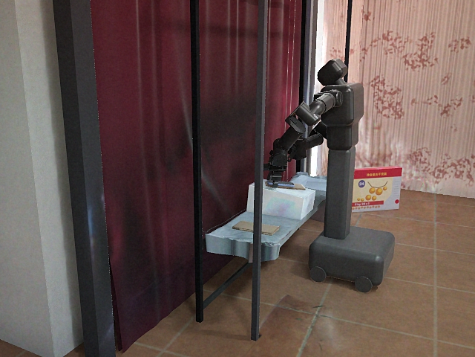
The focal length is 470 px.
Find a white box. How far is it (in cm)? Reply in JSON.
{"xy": [302, 201], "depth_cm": 269.9}
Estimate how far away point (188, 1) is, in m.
2.36
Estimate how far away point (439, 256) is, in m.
3.30
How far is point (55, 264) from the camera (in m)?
2.08
